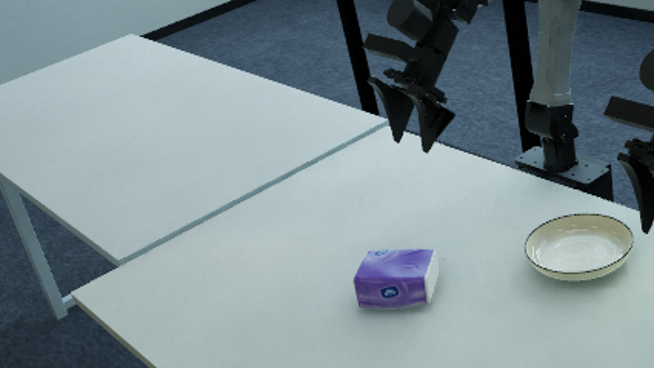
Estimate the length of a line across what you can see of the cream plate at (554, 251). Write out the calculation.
Physical size: about 18.0 cm
Edge pixels: (524, 247), (632, 247)
Size in the image = 632 - 524 = 108 px
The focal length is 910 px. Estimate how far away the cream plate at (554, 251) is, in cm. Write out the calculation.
Depth = focal length * physical size / size in the image = 910 * 18.0 / 108 = 151.7 cm
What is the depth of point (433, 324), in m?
1.46
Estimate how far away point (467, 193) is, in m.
1.79
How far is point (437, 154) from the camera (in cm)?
195.5
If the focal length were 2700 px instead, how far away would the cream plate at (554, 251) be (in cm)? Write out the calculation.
Depth = focal length * physical size / size in the image = 2700 * 18.0 / 108 = 450.0 cm
